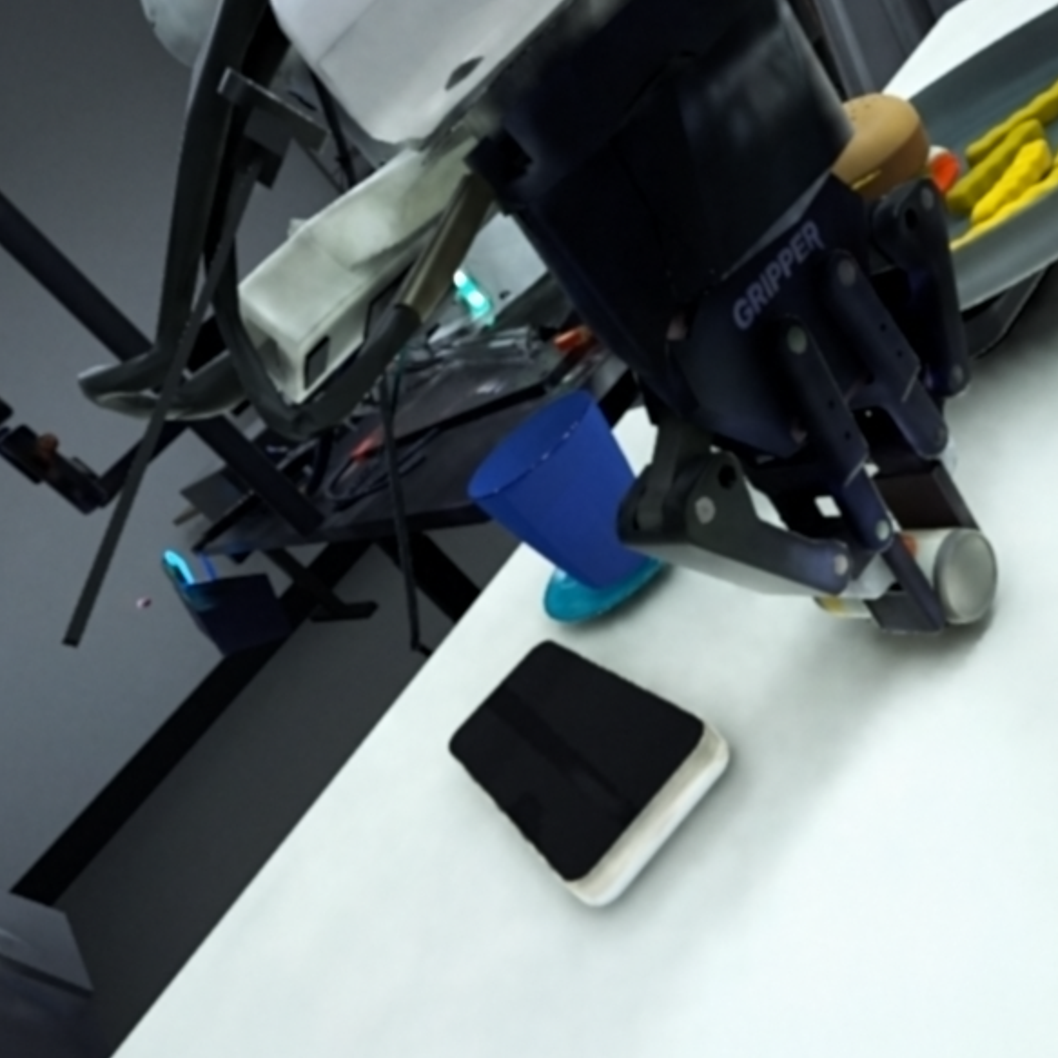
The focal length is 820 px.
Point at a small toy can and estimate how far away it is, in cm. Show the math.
Pixel: (946, 554)
Edge pixels: (940, 529), (985, 613)
Span in pixels = sqrt((985 - 940)^2 + (613 - 529)^2) = 95 px
Physical span ≈ 2.9 cm
Distance from the camera = focal length * physical span / span in pixels = 820 * 2.9 / 95 = 25.0 cm
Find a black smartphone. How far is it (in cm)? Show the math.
Pixel: (543, 768)
Edge pixels: (519, 833), (646, 688)
Span in pixels = sqrt((646 - 519)^2 + (833 - 688)^2) = 193 px
Physical span ≈ 7.1 cm
Distance from the camera = focal length * physical span / span in pixels = 820 * 7.1 / 193 = 30.2 cm
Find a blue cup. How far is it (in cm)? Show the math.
Pixel: (570, 450)
Edge pixels: (528, 545), (622, 451)
Span in pixels = sqrt((622 - 528)^2 + (545 - 451)^2) = 133 px
Physical span ≈ 6.5 cm
Distance from the camera = focal length * physical span / span in pixels = 820 * 6.5 / 133 = 40.1 cm
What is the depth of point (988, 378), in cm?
34.3
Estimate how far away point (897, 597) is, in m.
0.24
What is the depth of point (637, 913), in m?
0.26
